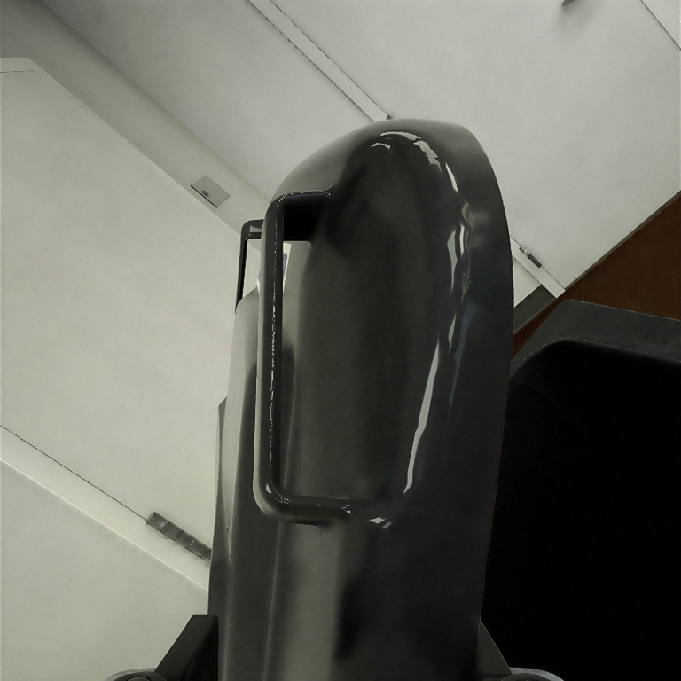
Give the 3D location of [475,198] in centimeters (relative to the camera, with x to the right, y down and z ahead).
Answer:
(3.1, -3.3, 13.3)

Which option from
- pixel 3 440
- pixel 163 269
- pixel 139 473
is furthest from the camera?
pixel 163 269

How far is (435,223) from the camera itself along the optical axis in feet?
0.429

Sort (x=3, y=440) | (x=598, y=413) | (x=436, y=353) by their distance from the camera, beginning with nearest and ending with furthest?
1. (x=436, y=353)
2. (x=598, y=413)
3. (x=3, y=440)

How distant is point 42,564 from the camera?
783 mm

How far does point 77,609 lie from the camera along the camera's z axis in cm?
77.4

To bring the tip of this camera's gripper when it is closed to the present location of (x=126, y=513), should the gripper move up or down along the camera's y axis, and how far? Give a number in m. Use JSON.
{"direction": "down", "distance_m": 0.190}

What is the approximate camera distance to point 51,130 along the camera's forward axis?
158.6 centimetres

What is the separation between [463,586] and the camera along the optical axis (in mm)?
128

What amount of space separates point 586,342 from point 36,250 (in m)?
1.106

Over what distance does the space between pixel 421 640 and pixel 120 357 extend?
3.682 ft

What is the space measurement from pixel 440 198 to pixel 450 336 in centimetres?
3.3

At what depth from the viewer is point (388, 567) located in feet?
0.415

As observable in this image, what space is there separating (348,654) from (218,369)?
126.6 centimetres

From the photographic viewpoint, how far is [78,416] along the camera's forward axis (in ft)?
3.214

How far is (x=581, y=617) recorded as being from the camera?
63.8 cm

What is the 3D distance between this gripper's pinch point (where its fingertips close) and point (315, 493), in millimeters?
42

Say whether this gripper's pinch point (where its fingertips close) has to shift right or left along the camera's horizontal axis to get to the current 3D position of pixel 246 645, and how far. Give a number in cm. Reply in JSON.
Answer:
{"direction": "left", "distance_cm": 3.3}

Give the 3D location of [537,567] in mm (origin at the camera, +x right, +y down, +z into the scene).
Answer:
(210, 242, 616)

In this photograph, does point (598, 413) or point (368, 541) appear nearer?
point (368, 541)

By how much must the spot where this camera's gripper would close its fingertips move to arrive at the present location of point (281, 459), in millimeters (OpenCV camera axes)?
(-18, -44, 35)

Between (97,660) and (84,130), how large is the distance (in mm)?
1495

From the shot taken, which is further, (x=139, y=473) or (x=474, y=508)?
(x=139, y=473)

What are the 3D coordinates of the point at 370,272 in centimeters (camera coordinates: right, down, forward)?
(0.8, -1.8, 15.4)

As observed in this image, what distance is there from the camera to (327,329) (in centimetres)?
17.1

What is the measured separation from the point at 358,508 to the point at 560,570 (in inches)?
22.93

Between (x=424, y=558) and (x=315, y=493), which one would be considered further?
(x=315, y=493)
